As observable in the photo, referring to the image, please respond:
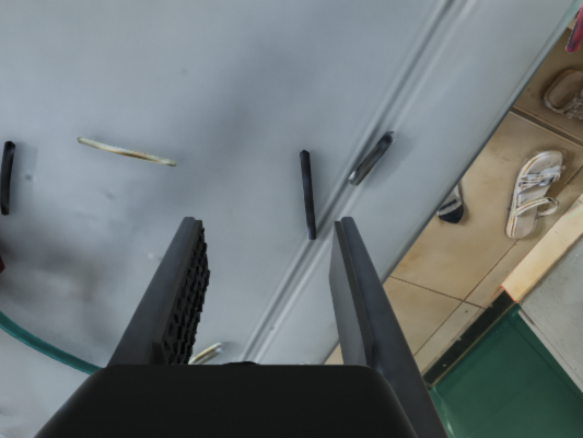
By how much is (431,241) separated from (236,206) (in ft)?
3.186

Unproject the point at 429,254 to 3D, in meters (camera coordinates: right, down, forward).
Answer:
(0.395, 0.102, 1.073)

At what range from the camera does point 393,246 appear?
0.637 feet

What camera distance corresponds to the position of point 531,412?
1036 mm

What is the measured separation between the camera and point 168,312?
0.084 meters

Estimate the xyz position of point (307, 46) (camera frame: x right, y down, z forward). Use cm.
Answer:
(0.6, -6.7, 14.3)

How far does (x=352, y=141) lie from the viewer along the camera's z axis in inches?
6.44

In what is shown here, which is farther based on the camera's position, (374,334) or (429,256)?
(429,256)

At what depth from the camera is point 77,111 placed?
0.490ft

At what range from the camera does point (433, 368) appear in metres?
1.333

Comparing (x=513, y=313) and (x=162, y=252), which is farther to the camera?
(x=513, y=313)

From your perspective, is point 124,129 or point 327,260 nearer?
point 124,129

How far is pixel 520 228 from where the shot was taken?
3.347ft

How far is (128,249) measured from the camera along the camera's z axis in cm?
18.5

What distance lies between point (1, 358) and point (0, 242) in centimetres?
9.2

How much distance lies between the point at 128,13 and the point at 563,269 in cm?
116.9

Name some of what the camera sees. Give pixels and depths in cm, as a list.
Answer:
- short black offcut (9, 150): 15.3 cm
- dark offcut (377, 150): 16.2 cm
- white sandal (526, 194): 96.8 cm
- thin cream strip (109, 149): 15.6 cm
- short black rod (309, 189): 17.0 cm

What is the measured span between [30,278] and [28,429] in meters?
0.148
